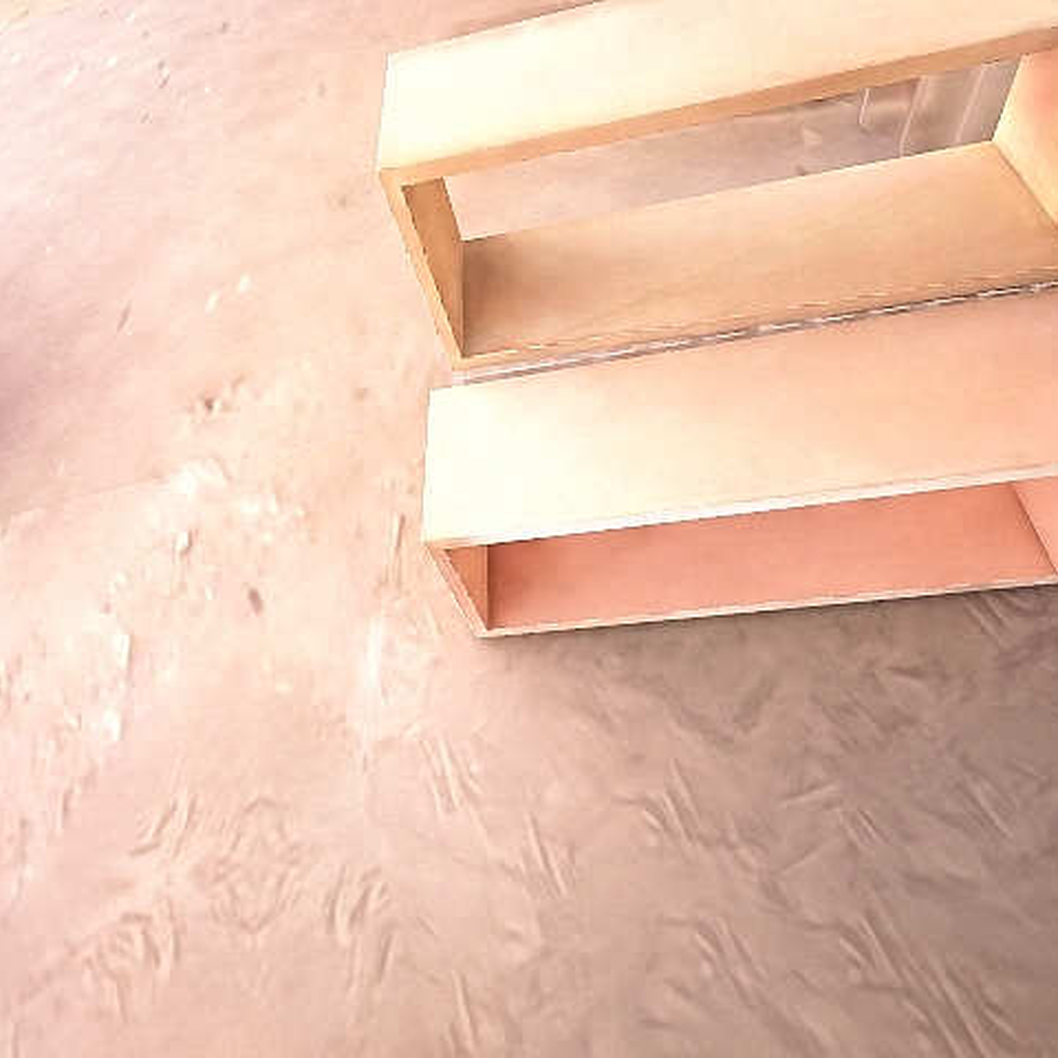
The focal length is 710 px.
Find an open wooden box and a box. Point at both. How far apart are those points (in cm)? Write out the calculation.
Open wooden box: at (642, 261), depth ≈ 50.1 cm
Box: at (913, 481), depth ≈ 37.3 cm
Difference across the image ≈ 19.9 cm
Depth difference = 50.1 - 37.3 = 12.8 cm
Straight-line distance = √(difference across the image² + depth difference²) = √(19.9² + 12.8²) = 23.7 cm
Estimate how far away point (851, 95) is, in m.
0.78
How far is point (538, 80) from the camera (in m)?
0.39
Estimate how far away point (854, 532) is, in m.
0.50
